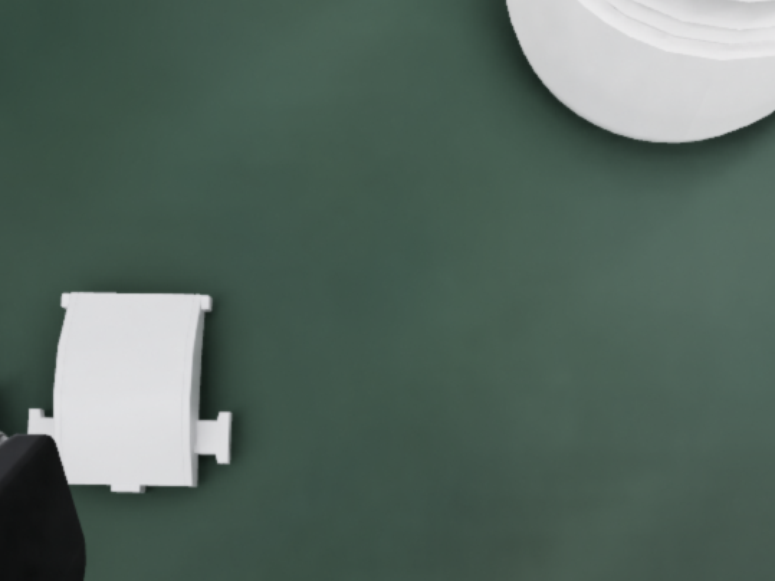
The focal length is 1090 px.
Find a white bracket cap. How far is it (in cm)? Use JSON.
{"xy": [104, 341], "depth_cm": 16.7}
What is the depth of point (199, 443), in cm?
16.8
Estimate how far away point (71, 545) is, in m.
0.087
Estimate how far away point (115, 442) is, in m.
0.165
